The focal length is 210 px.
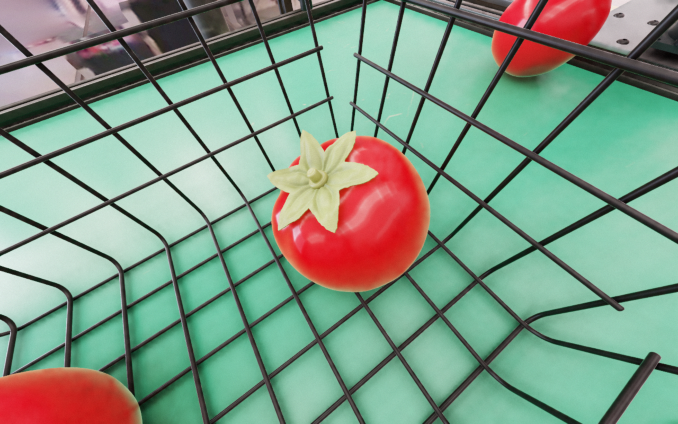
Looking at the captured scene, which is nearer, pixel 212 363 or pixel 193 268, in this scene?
pixel 212 363

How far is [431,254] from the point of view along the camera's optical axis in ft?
0.397

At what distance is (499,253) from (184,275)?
7.42 inches

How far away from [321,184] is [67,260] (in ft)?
0.635

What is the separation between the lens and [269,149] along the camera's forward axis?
0.585 feet

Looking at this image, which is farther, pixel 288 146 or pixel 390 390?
pixel 288 146

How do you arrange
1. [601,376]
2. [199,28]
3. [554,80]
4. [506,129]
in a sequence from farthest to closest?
[199,28], [554,80], [506,129], [601,376]

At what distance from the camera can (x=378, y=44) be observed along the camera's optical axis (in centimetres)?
26.1

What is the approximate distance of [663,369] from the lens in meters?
0.058

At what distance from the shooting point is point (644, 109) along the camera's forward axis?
0.547 ft

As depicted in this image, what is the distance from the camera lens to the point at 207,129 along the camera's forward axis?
20.0 centimetres

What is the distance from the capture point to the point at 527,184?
0.140 m

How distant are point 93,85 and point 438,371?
42.2 cm

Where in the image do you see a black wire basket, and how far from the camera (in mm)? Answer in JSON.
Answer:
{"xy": [618, 61], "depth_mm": 49}

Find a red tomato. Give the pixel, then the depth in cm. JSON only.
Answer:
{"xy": [351, 197], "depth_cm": 6.7}

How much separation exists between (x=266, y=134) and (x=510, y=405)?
0.230 m

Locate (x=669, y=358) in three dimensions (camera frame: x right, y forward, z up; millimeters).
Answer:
(145, 90, -64)

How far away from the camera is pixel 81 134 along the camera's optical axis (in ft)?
0.697

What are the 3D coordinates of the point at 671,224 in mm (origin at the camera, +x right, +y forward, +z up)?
(192, 118, -7)
